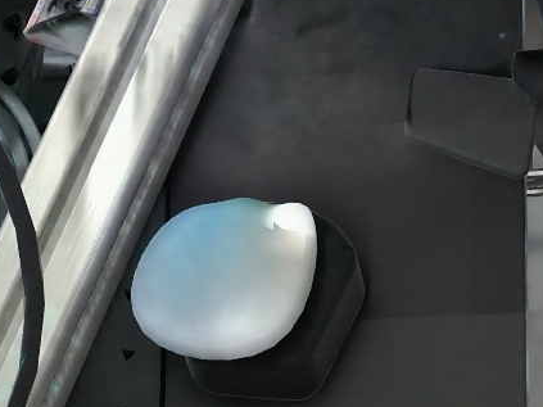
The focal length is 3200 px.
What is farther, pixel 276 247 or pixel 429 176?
pixel 429 176

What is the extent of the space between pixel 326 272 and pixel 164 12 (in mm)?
126

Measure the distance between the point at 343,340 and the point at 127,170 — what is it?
103mm

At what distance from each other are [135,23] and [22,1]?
77 mm

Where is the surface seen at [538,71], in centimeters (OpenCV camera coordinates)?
(10.2, -5.0, 122.2)

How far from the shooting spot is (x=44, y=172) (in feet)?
3.959

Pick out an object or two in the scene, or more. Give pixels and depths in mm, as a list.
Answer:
- white rounded gadget (227, 312): 1149 mm

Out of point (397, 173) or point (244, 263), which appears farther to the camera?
point (397, 173)

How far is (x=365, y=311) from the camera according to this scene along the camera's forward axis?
121.8 centimetres

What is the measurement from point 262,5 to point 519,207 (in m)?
0.141

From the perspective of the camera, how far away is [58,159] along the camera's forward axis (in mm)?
1208

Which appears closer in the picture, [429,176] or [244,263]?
[244,263]

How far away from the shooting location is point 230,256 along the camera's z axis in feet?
3.799

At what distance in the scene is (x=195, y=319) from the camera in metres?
1.151

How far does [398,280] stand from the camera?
4.011 ft

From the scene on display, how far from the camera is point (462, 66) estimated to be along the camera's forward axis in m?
1.264

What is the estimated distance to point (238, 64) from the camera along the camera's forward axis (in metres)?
1.279

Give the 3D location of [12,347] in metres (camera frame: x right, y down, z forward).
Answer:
(-0.095, 0.053, 1.173)
